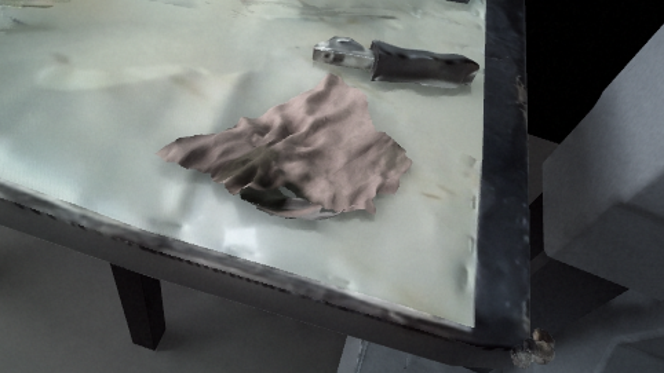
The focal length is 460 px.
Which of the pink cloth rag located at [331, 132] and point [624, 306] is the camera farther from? Point [624, 306].
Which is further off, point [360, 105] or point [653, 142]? Point [653, 142].
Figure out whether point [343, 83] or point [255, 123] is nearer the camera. Point [255, 123].
